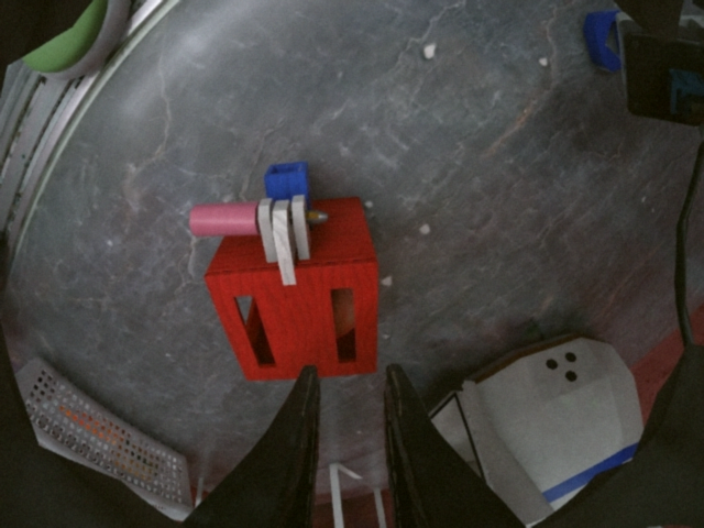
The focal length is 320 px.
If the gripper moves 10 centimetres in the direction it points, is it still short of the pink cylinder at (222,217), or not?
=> No.
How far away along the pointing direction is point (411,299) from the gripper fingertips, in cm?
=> I'd say 12.6 centimetres.
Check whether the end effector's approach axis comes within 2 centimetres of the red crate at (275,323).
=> No.
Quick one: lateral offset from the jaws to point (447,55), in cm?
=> My estimate is 5.4 centimetres right.
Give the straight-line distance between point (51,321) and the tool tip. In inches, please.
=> 13.8 inches away.
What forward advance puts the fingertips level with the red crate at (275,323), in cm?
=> 4.3 centimetres ahead.
